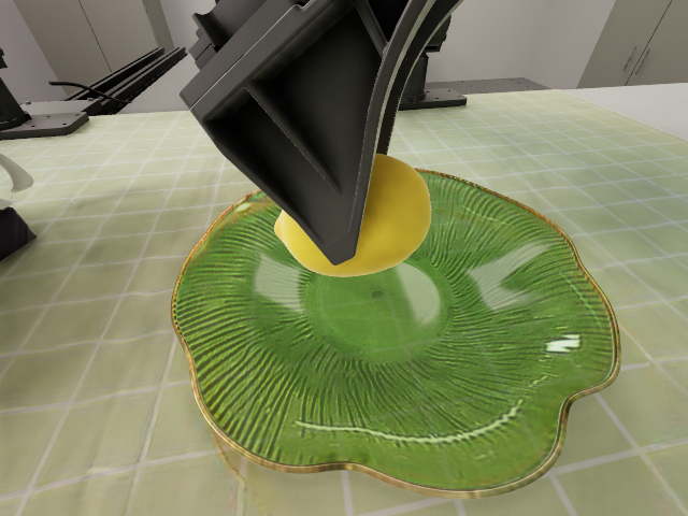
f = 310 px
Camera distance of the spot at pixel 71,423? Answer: Approx. 15.1 centimeters
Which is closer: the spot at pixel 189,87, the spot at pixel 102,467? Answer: The spot at pixel 189,87
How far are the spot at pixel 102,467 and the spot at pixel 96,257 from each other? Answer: Approx. 16.5 centimeters
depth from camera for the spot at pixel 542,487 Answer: Approx. 13.0 centimeters
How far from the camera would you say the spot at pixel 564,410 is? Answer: Approx. 11.4 centimeters
